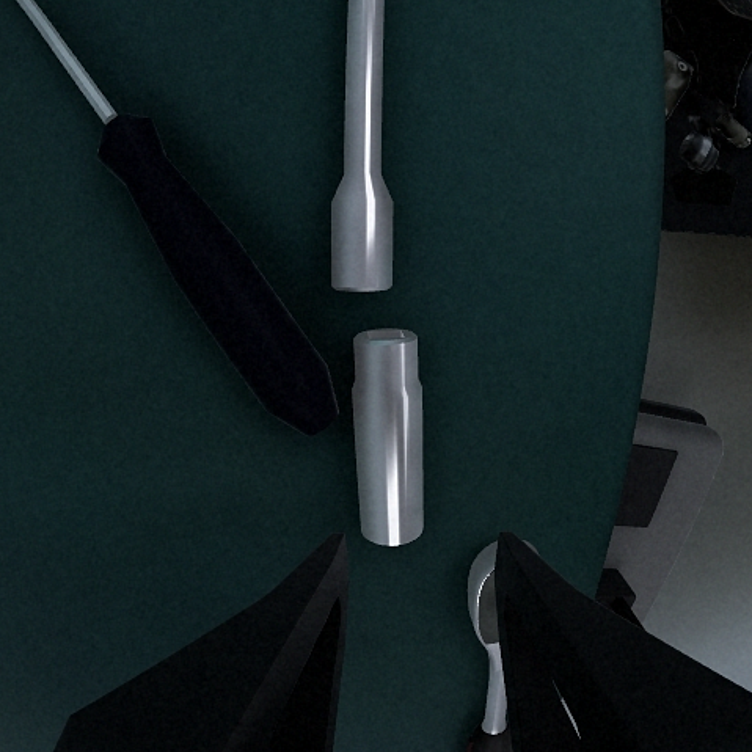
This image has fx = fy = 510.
forward distance from fingertips along the gripper's axis to the silver deep socket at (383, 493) (inches) = 1.4
jaw alignment to the long silver extension bar (inches; use signs: + is left and up) = (0.6, 2.8)
lateral correction for the silver deep socket (inches; count left as positive) = 0.4
gripper advance to level with the long silver extension bar (inches) = 1.8
the surface at (484, 746) lateral side vs the fingertips = right
wrist frame vert delta from the tool axis to the surface at (484, 746) (inches; positive means up) = -6.3
end effector advance needed to reach the surface at (418, 493) (inches) = 1.6
